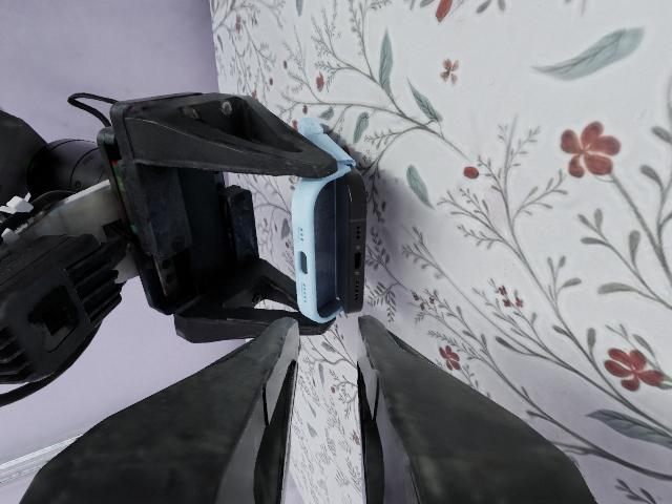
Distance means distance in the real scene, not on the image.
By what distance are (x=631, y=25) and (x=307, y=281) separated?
13.7 centimetres

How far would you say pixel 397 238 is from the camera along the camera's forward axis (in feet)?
0.725

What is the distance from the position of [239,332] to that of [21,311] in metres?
0.093

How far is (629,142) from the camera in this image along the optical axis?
0.111 meters

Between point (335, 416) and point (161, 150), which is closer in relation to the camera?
point (161, 150)

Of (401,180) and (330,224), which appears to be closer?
(330,224)

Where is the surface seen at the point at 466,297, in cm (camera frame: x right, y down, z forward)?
(6.4, 2.2, 18.2)

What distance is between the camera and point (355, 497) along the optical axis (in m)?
0.373

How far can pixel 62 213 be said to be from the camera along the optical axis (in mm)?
161

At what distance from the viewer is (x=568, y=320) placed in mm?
139

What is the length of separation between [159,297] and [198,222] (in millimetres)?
50

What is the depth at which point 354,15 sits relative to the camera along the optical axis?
211mm

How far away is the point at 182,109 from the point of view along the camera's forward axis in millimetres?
153

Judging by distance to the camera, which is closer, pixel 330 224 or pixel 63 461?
pixel 63 461

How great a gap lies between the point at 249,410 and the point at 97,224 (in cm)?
15.9

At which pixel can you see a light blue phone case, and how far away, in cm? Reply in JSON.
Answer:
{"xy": [321, 230], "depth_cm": 17.2}

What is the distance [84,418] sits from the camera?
0.671m

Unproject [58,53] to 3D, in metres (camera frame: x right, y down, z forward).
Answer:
(-0.336, -0.241, 0.449)
